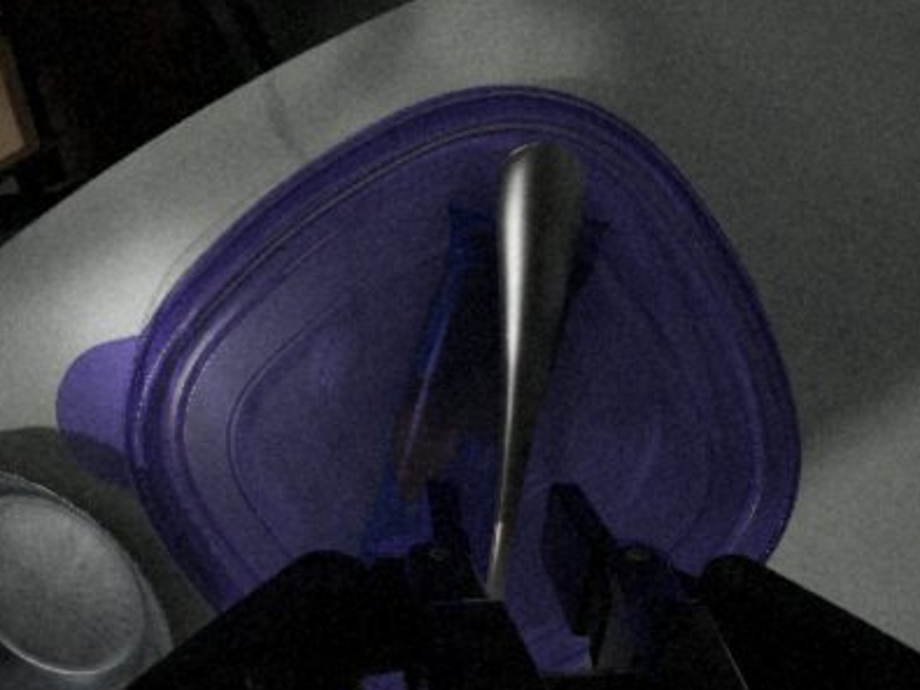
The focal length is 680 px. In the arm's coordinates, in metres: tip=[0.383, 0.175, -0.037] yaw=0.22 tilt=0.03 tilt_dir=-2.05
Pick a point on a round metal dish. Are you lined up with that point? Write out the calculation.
Round metal dish: at (3, 628)
Spot straight below the gripper: (491, 498)
Offset right in the picture ≈ -0.195 m
Offset up in the picture ≈ -0.103 m
Picture right, in the arm's axes = (cos(yaw), sin(yaw)) = (cos(0.22), sin(0.22)) = (0.976, 0.218)
Picture up, in the arm's axes = (-sin(yaw), cos(yaw)) = (-0.218, 0.976)
Move = offset right × picture right + offset up × picture up = -0.195 × (0.976, 0.218) + (-0.103) × (-0.218, 0.976) = (-0.168, -0.143) m
New position = tip + move = (0.383, 0.175) + (-0.168, -0.143) = (0.215, 0.032) m
Distance to move = √((-0.168)² + (-0.143)²) = 0.221 m
Lined up (within 0.02 m)? 0.221 ≥ 0.02, so no
